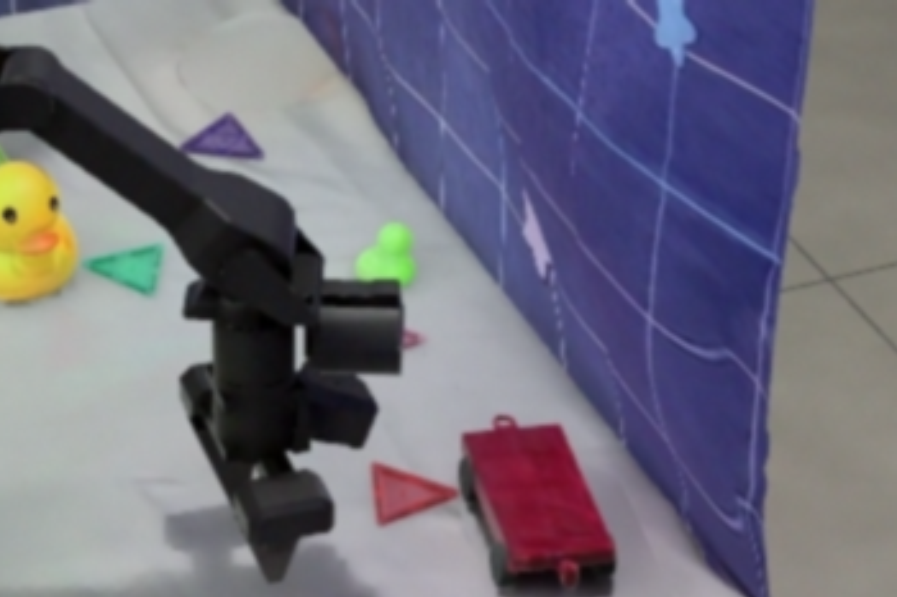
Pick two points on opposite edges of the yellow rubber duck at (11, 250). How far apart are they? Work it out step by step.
Real span: about 10.8 cm
Edge pixels: (11, 162), (11, 299)
Span in pixels = 299 - 162 = 137 px
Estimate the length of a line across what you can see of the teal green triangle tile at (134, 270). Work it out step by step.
Real span: about 5.9 cm
Edge pixels: (87, 270), (161, 270)
Span in pixels = 161 - 87 = 74 px
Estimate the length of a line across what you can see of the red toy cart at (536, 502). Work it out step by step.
Real span: about 8.0 cm
Edge pixels: (487, 520), (586, 484)
Span in pixels = sqrt((586 - 487)^2 + (520 - 484)^2) = 105 px
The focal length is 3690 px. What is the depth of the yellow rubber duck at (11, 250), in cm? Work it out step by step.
Distance from the camera = focal length * real span / span in pixels = 3690 * 10.8 / 137 = 290.9 cm
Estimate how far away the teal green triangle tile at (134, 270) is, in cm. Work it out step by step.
Distance from the camera = focal length * real span / span in pixels = 3690 * 5.9 / 74 = 294.2 cm
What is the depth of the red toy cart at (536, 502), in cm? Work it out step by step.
Distance from the camera = focal length * real span / span in pixels = 3690 * 8.0 / 105 = 281.1 cm
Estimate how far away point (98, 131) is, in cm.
239.6
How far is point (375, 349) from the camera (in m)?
2.48
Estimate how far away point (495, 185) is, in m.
2.92
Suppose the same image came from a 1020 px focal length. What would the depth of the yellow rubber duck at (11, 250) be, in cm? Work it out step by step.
Distance from the camera = focal length * real span / span in pixels = 1020 * 10.8 / 137 = 80.4 cm
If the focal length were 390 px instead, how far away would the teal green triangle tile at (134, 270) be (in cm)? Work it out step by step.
Distance from the camera = focal length * real span / span in pixels = 390 * 5.9 / 74 = 31.1 cm
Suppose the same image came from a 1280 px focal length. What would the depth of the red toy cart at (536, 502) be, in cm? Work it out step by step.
Distance from the camera = focal length * real span / span in pixels = 1280 * 8.0 / 105 = 97.5 cm
